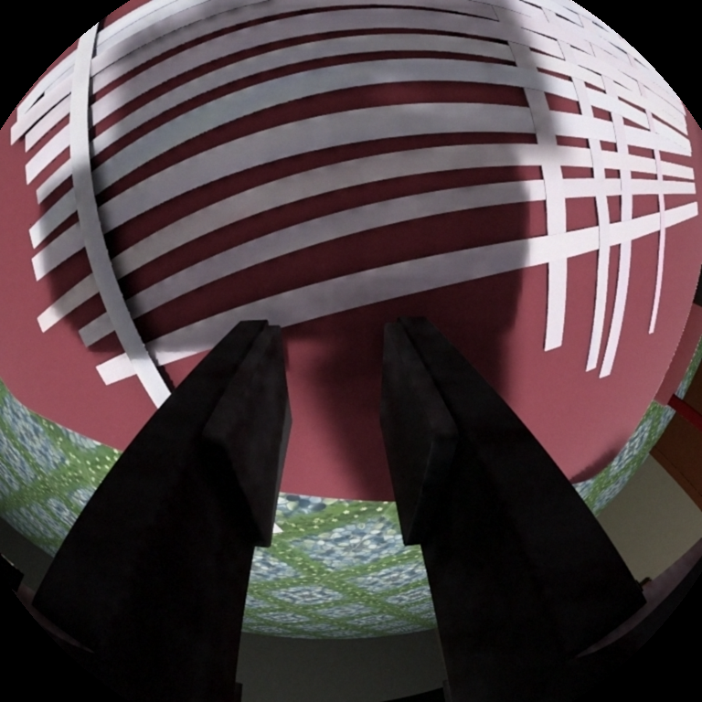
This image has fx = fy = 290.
**Distance from the white strip at <115, 310> to the surface at <342, 376>? I need it in inches. Roughly is fine. Write numbers in words.**
Three inches.

**how far away is the surface at <156, 260> from the camera in this shot
I need it in inches. Roughly is fine. Write numbers in words.**
Three inches.

**What's the distance to the surface at <268, 246> from the camera position? I need it in inches. Roughly is fine. Write numbers in words.**
Three inches.

**Tell me the distance from the camera to the surface at <519, 352>. I need it in inches. Roughly is fine. Write numbers in words.**
Four inches.

**Could you estimate how far the surface at <398, 225> is from the camera? I need it in inches. Roughly is fine. Write numbers in words.**
Three inches.

